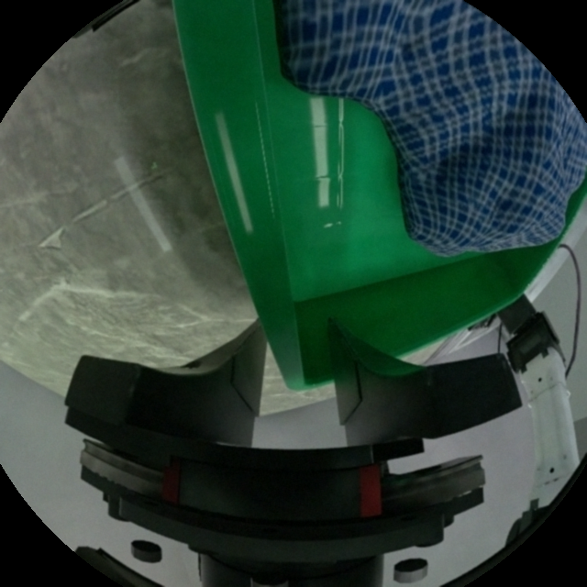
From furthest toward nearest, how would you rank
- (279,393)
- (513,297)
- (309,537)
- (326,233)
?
1. (279,393)
2. (513,297)
3. (326,233)
4. (309,537)

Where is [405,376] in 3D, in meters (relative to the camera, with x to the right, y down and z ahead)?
(0.022, 0.016, 0.040)

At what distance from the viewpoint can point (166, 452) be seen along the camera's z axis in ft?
0.082

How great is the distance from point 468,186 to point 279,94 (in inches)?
3.22

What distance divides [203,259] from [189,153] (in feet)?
0.196

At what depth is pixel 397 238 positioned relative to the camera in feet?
0.464

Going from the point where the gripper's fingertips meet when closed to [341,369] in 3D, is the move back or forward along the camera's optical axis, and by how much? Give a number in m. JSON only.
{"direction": "back", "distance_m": 0.037}

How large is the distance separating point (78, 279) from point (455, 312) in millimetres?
269

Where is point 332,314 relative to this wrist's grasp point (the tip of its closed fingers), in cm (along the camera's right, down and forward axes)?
(2.5, 0.0, 2.0)

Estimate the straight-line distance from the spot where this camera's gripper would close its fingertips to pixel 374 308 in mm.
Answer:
60

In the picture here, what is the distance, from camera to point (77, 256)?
93 millimetres

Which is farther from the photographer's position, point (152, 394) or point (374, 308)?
point (374, 308)

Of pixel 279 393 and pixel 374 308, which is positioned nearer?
pixel 374 308

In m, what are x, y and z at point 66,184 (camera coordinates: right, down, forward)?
(-0.106, -0.051, 0.064)

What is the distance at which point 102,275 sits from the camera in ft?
0.356

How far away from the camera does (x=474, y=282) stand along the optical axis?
16.8 cm

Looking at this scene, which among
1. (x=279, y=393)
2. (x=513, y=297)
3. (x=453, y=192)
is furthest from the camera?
(x=279, y=393)

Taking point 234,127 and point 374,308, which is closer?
point 234,127

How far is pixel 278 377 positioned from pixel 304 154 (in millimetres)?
267

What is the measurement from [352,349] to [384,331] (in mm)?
72

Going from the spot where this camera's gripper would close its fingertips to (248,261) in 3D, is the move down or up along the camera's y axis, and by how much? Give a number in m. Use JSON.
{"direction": "up", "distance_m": 0.021}

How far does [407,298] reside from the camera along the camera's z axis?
0.539 feet

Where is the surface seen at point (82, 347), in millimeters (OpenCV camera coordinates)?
(-198, 50, 152)

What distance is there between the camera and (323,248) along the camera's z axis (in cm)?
13.4

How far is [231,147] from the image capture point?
0.100ft

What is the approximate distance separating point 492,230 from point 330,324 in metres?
0.099

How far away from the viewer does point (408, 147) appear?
76mm
